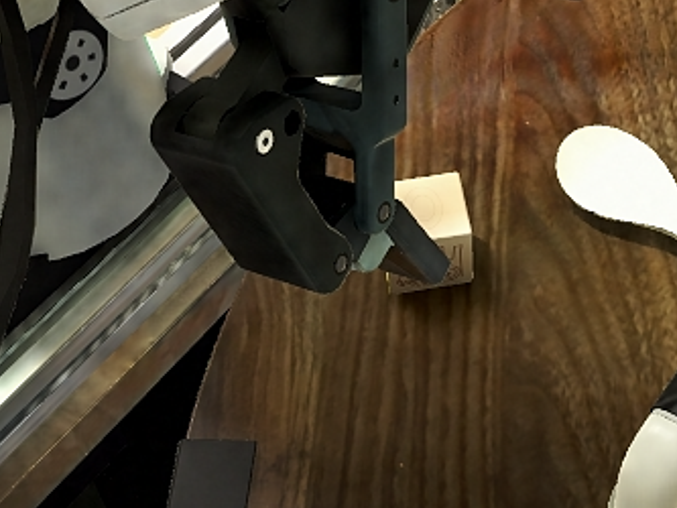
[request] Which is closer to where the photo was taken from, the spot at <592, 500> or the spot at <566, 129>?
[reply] In the comparison between the spot at <592, 500> and the spot at <566, 129>, the closer to the camera is the spot at <592, 500>.
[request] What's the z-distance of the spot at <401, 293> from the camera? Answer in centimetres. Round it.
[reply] The scene depth at the spot at <401, 293> is 66 centimetres.
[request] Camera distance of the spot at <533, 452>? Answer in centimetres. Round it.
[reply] From the viewpoint of this photo, the spot at <533, 452> is 61 centimetres away.
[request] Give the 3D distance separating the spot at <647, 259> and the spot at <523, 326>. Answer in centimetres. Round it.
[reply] The distance from the spot at <647, 259> to the spot at <523, 326> is 5 centimetres.
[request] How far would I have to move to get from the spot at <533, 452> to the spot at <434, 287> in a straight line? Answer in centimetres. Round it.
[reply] As the crow flies, the spot at <533, 452> to the spot at <434, 287> is 8 centimetres.
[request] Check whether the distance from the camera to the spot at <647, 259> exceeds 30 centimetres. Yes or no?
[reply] yes
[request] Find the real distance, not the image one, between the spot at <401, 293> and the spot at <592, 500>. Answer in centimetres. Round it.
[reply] The straight-line distance between the spot at <401, 293> and the spot at <592, 500> is 11 centimetres.
